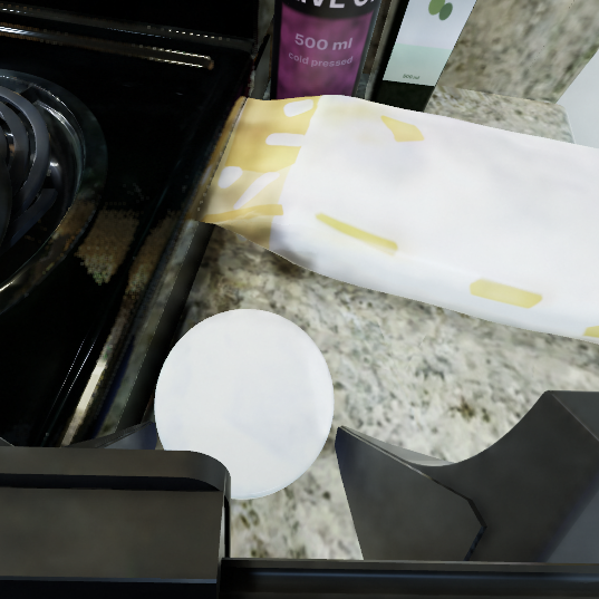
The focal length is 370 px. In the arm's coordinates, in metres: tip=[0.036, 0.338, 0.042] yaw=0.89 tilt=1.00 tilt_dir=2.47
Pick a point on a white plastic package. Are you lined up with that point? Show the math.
White plastic package: pixel (388, 203)
Spot straight below the gripper: (247, 444)
Offset right in the image ≈ 0.077 m
Offset up in the image ≈ 0.123 m
Image right, in the arm's axes = (cos(yaw), sin(yaw)) = (cos(0.89), sin(0.89)) = (0.629, 0.777)
Image up, in the arm's axes = (-sin(yaw), cos(yaw)) = (-0.777, 0.629)
Move = offset right * image right + offset up * image up = 0.077 * (0.629, 0.777) + 0.123 * (-0.777, 0.629) = (-0.047, 0.137) m
Target = tip + move = (0.036, 0.338) + (-0.047, 0.137) = (-0.011, 0.475) m
Distance to move = sqrt((-0.047)^2 + 0.137^2) = 0.145 m
Lined up (within 0.02 m)? 0.145 >= 0.02, so no
